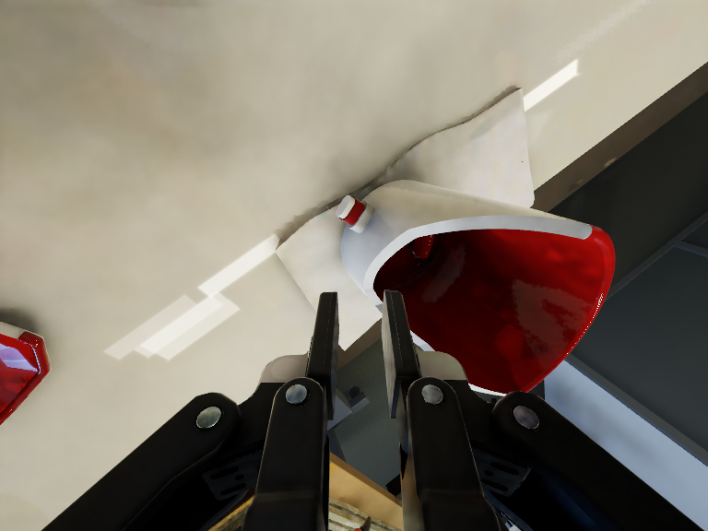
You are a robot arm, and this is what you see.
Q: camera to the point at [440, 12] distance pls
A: 15.0 cm.
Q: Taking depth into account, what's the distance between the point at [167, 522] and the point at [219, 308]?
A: 12.5 cm.
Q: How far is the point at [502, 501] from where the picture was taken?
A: 6.8 cm.
